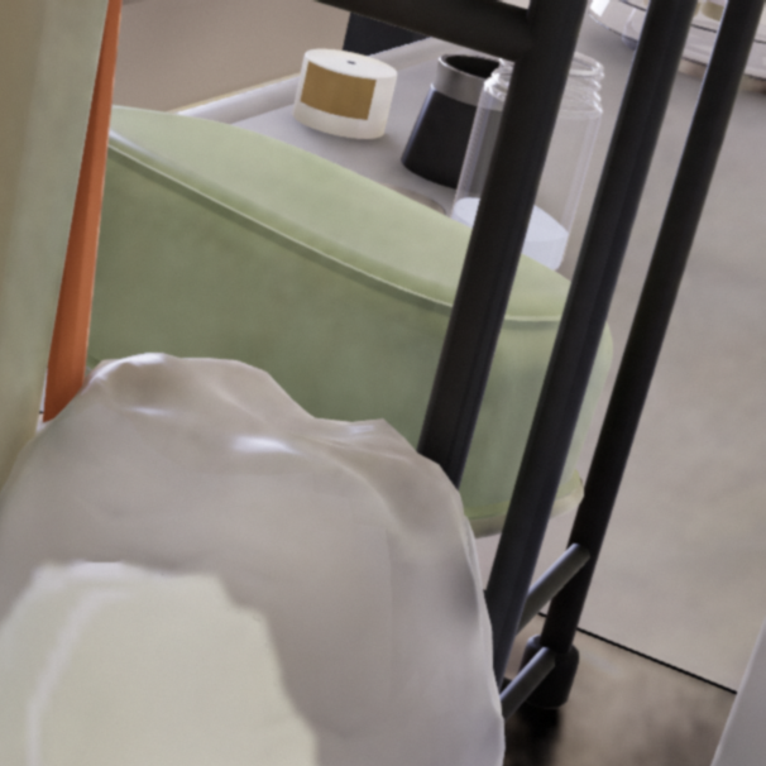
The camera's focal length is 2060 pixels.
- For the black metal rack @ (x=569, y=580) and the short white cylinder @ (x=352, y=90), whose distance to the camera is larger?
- the short white cylinder
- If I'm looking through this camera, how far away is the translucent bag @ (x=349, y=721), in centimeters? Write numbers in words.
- thirty-one centimetres
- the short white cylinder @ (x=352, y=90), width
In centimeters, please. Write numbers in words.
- five centimetres
